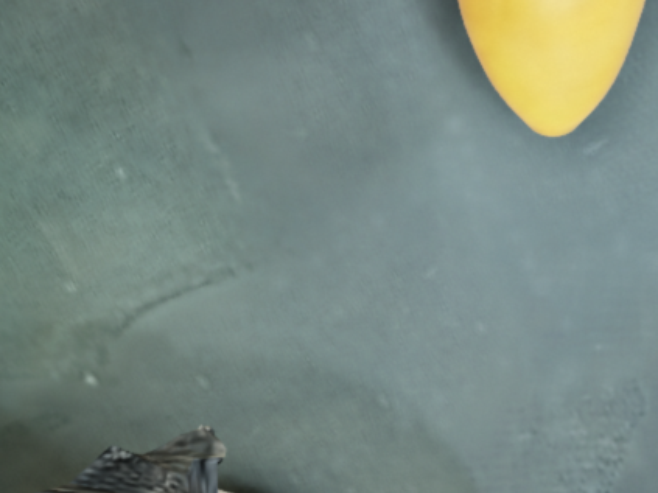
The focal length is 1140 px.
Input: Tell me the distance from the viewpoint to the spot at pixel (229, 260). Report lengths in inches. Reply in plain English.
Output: Close to 9.4 inches.
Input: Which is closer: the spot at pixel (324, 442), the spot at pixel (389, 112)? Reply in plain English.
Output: The spot at pixel (389, 112).
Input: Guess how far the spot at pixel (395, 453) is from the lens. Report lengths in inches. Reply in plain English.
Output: I'd estimate 10.1 inches.
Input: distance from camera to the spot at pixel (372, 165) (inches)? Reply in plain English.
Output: 8.9 inches from the camera.
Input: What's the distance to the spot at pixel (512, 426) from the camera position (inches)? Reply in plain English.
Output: Around 9.9 inches.
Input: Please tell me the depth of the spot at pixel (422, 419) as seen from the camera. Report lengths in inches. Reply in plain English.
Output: It's 9.9 inches away.
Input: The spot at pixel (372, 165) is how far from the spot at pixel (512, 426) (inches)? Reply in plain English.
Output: Roughly 2.7 inches in a straight line.
